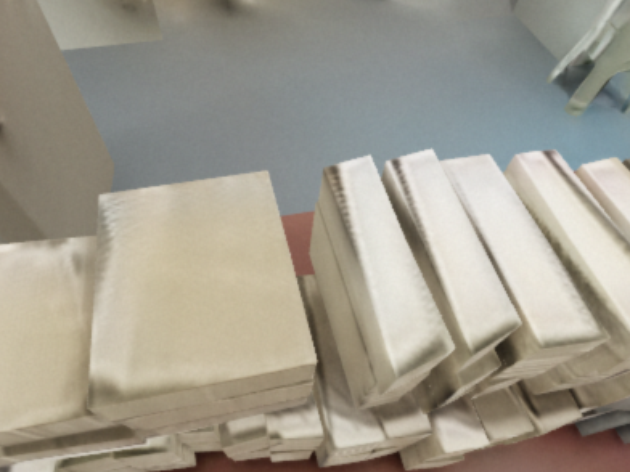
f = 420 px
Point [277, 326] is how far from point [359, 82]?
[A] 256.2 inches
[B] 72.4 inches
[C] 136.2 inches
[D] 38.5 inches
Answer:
[B]
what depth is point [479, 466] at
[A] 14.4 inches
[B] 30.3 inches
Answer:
[A]
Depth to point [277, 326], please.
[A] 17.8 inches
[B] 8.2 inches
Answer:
[B]
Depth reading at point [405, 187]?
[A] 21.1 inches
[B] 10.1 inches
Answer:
[B]
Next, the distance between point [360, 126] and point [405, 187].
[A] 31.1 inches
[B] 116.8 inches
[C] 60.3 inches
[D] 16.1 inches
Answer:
[C]
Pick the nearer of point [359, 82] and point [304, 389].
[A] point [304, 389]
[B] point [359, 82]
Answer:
[A]
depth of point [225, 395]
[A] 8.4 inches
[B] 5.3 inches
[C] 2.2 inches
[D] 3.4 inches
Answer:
[A]
